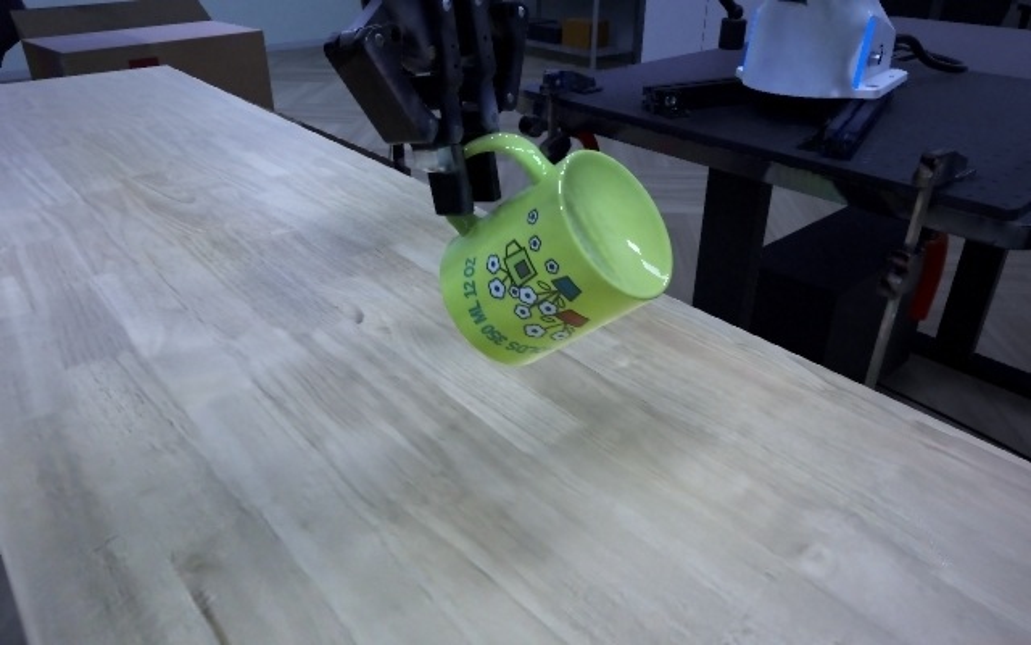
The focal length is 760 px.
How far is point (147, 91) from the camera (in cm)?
137.8
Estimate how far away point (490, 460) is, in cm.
47.3
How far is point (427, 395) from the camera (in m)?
0.534
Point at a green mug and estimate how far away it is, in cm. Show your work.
Position in the image: (516, 310)
Edges: (439, 283), (639, 181)
Size in pixels = √((639 - 439)² + (283 - 181)²) = 225 px
Physical size ≈ 12.1 cm
Distance = focal length × physical size / size in pixels = 760 × 12.1 / 225 = 40.9 cm
